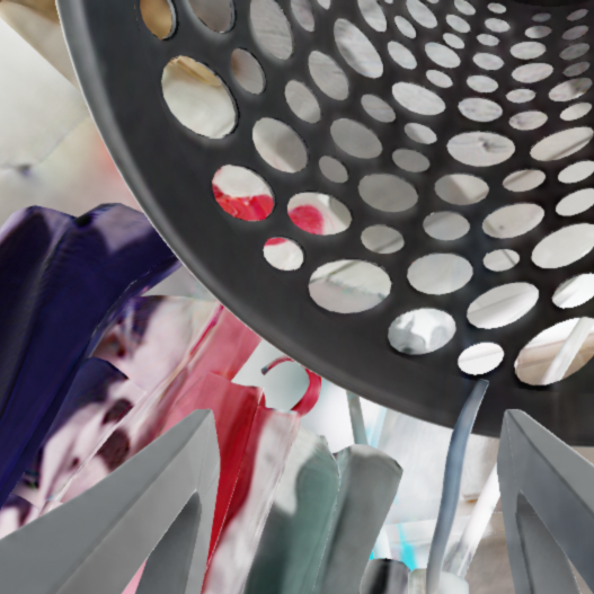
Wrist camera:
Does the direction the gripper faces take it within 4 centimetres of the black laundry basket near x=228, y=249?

No.

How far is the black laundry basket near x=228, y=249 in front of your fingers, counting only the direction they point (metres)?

Roughly 0.241 metres.

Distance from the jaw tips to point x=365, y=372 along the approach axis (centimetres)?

Roughly 23.6 centimetres.

